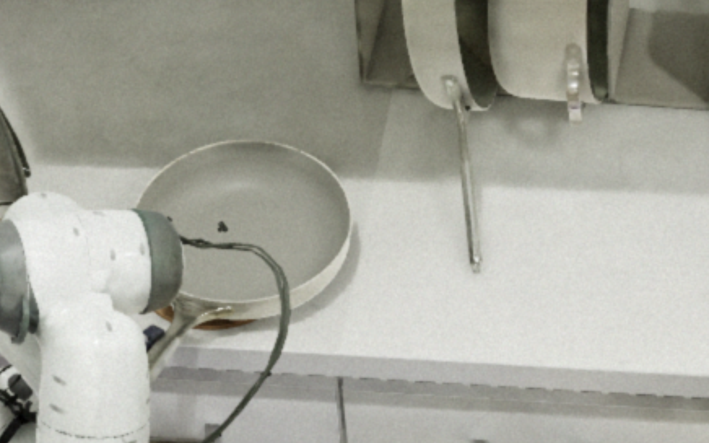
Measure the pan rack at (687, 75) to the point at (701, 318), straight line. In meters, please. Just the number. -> 0.41
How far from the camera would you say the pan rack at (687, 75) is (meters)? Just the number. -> 4.83
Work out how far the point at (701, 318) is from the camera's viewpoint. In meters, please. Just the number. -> 4.54
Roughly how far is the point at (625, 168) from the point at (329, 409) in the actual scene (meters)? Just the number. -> 0.46
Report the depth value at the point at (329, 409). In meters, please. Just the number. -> 4.63
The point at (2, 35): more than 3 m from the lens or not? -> Yes.
